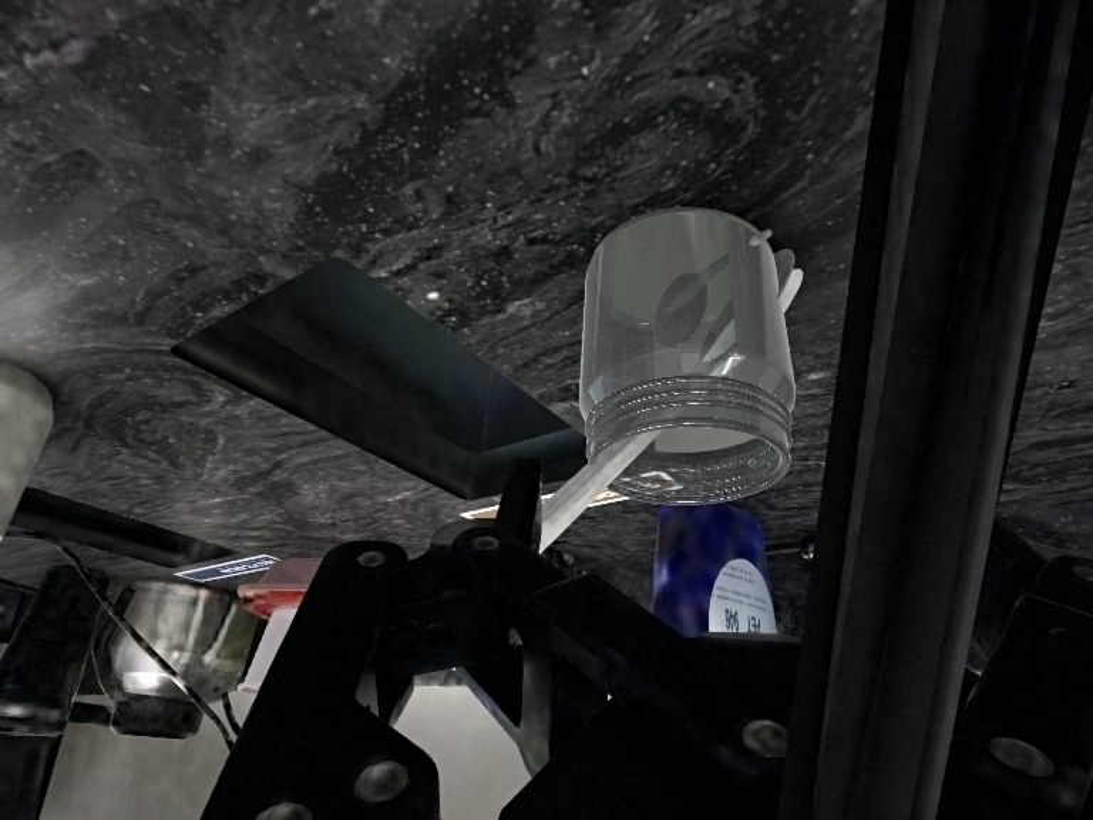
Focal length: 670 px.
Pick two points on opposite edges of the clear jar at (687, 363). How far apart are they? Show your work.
Physical size ≈ 10.7 cm
Opposite edges: (687, 207), (687, 505)
Size in pixels = 505 − 207 = 298 px
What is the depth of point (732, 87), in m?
0.198
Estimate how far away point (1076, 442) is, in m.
0.370
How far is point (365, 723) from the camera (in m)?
0.077
